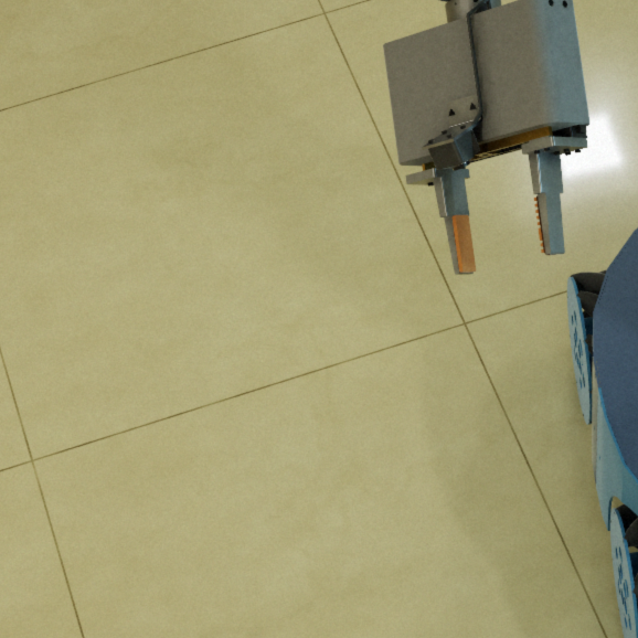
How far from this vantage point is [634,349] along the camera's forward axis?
8.196 ft

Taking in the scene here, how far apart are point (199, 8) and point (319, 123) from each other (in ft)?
0.974

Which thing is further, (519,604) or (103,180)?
(103,180)

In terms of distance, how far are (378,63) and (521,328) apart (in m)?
0.511

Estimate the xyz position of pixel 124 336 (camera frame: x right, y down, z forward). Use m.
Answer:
(-0.258, 0.023, 2.907)

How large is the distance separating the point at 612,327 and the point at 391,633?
0.451 m

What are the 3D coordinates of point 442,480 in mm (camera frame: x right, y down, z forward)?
(153, 201, 2730)

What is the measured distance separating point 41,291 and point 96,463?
0.960 ft

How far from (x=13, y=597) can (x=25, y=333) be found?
0.399 metres

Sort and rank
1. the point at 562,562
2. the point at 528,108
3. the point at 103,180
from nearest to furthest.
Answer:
the point at 528,108 → the point at 562,562 → the point at 103,180

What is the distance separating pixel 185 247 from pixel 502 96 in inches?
62.63

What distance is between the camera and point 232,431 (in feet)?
9.194

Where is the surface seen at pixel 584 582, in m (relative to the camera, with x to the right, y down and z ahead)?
(0.318, 0.315, 2.628)

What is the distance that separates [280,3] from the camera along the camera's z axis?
3237 millimetres

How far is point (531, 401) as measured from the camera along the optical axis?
109.72 inches

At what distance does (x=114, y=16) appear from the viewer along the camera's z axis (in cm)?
325.4

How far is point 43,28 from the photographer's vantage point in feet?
10.672

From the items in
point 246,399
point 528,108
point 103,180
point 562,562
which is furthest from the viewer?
point 103,180

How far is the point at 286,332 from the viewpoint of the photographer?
9.467 ft

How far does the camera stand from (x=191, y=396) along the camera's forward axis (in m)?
2.839

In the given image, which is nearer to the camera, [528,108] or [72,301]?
[528,108]

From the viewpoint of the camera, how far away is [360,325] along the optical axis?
9.454 ft

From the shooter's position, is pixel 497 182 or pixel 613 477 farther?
pixel 497 182
